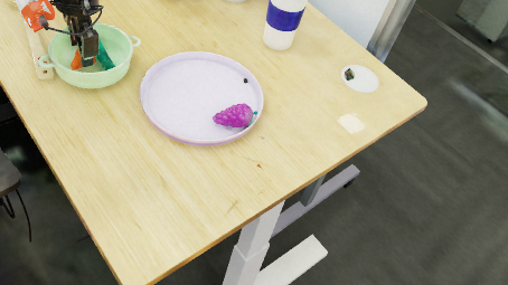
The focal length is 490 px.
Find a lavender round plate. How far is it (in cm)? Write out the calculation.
Position in the image: (189, 92)
Edges: (140, 98), (262, 98)
Span in the image = 262 − 140 = 122 px
Physical span ≈ 24.8 cm
Depth = focal length × physical span / span in the image = 490 × 24.8 / 122 = 99.6 cm
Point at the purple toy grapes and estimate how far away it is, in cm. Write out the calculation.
Position in the image: (225, 119)
Edges: (213, 120), (257, 112)
Span in the image = √((257 − 213)² + (120 − 112)²) = 45 px
Physical span ≈ 8.6 cm
Depth = focal length × physical span / span in the image = 490 × 8.6 / 45 = 93.6 cm
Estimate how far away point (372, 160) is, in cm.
206.8
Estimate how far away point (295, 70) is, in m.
1.118
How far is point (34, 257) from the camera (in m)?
1.496
